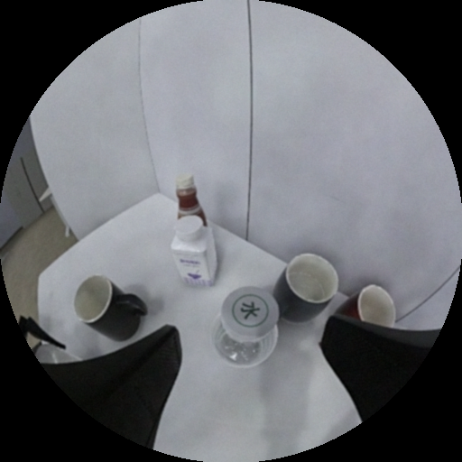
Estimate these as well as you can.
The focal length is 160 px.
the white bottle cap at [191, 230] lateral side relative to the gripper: left
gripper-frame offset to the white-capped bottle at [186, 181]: 3.3 inches to the left; 5.3 inches up; 6.8 inches forward
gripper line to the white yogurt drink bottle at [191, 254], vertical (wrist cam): 0.9 inches up
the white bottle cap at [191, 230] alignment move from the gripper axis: 2.5 inches to the left; 2.2 inches up
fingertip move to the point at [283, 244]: 3.5 inches to the right; 1.2 inches up; 9.1 inches forward
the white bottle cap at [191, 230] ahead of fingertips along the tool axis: 5.6 inches
